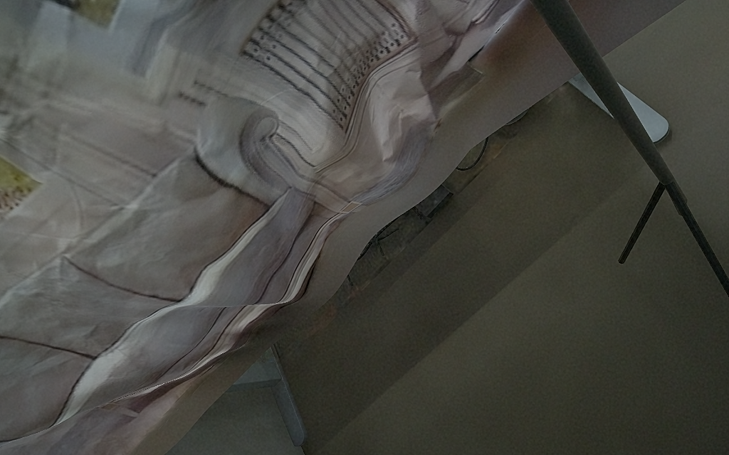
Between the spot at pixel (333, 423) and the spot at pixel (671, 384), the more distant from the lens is the spot at pixel (333, 423).
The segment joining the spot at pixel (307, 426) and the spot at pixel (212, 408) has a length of 35 centimeters.
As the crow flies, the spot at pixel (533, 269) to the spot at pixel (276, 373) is 101 centimeters.
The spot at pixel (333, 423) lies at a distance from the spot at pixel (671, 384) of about 105 centimeters.
